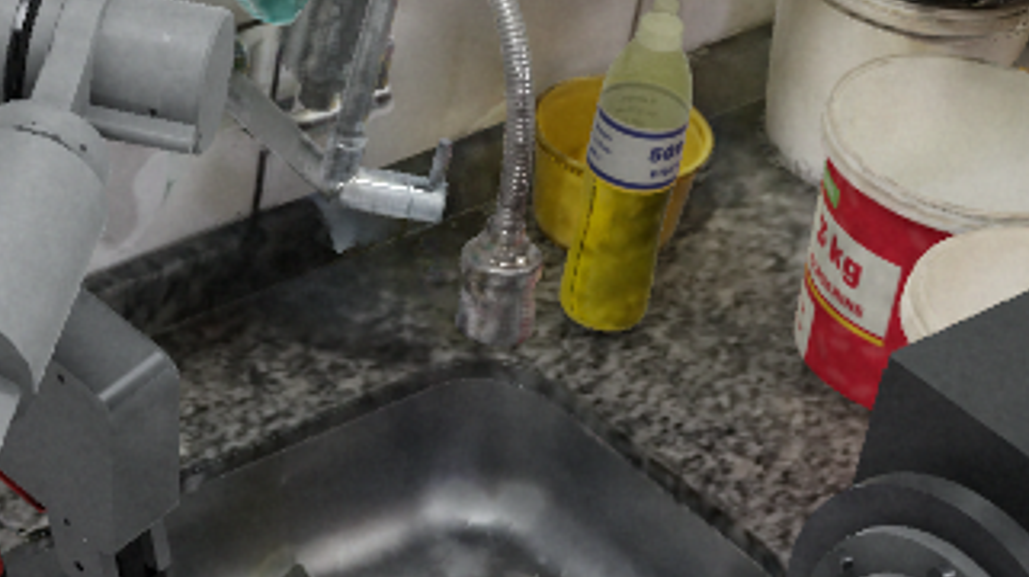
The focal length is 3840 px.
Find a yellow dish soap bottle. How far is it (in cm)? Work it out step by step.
Pixel: (649, 165)
Edge pixels: (583, 176), (672, 194)
Apparent span = sqrt((672 - 583)**2 + (194 - 176)**2) = 91 px
Actual span ~ 5.7 cm
Distance = focal length * actual span / apparent span = 3840 * 5.7 / 91 = 240.5 cm
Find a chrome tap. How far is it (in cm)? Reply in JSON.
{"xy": [331, 88], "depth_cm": 227.5}
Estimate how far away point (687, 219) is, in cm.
259.0
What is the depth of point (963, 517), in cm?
158.8
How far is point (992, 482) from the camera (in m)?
1.626
